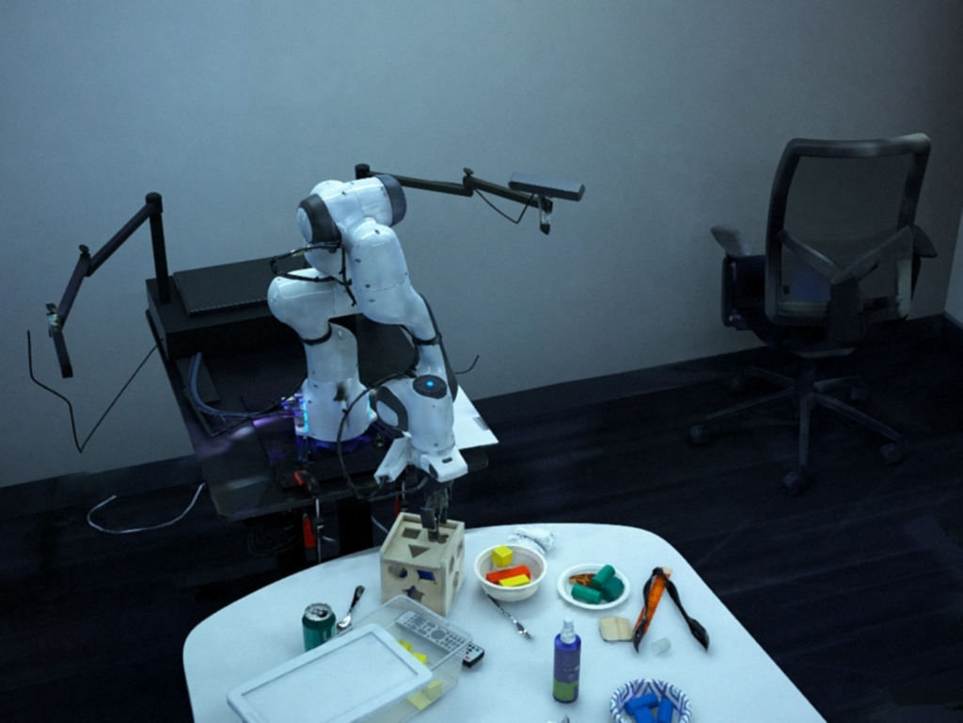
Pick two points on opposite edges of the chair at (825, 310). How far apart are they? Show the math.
True size: about 56.8 cm
Opposite edges: (721, 300), (906, 318)
Size in the image = sqrt((906 - 721)^2 + (318 - 300)^2) = 186 px
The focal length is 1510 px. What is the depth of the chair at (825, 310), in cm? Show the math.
Distance = focal length * true size / size in the image = 1510 * 56.8 / 186 = 461.1 cm
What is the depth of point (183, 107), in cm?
423.9
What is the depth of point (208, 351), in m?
3.738
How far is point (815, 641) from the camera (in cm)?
416.7
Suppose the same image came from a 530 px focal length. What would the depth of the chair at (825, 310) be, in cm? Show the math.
Distance = focal length * true size / size in the image = 530 * 56.8 / 186 = 161.8 cm
